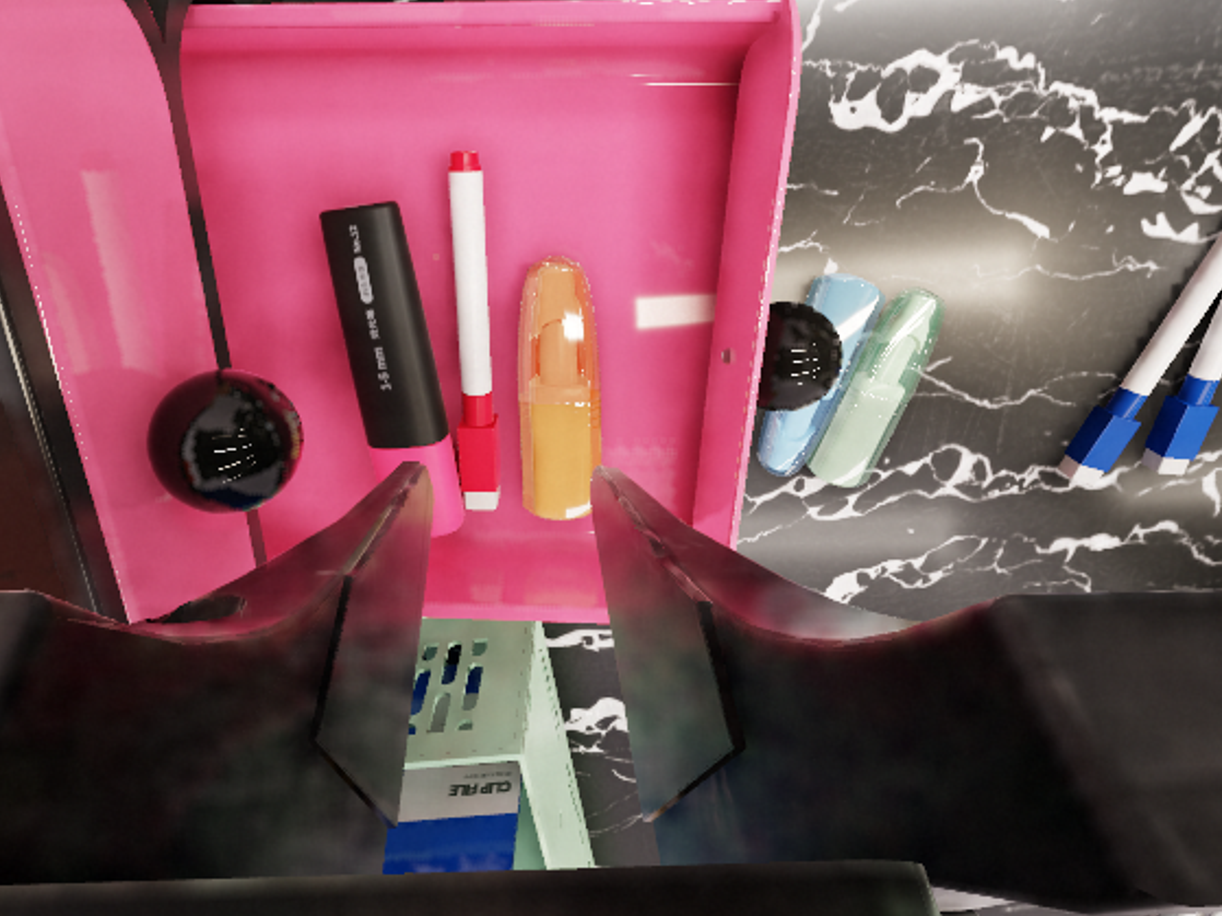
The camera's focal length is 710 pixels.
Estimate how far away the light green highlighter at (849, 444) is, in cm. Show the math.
Real span ≈ 4.2 cm
Edge pixels: (830, 482), (876, 395)
Apparent span = √((876 − 830)² + (482 − 395)²) = 98 px
Depth = focal length × real span ÷ apparent span = 710 × 4.2 ÷ 98 = 30.4 cm
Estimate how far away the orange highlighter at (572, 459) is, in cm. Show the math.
Real span ≈ 2.5 cm
Edge pixels: (522, 461), (600, 458)
Apparent span = √((600 − 522)² + (461 − 458)²) = 78 px
Depth = focal length × real span ÷ apparent span = 710 × 2.5 ÷ 78 = 22.8 cm
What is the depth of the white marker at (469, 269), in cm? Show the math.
Real span ≈ 7.2 cm
Edge pixels: (464, 150), (475, 395)
Apparent span = √((475 − 464)² + (395 − 150)²) = 245 px
Depth = focal length × real span ÷ apparent span = 710 × 7.2 ÷ 245 = 20.9 cm
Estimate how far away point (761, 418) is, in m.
0.31
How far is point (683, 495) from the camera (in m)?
0.25
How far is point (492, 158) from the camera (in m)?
0.20
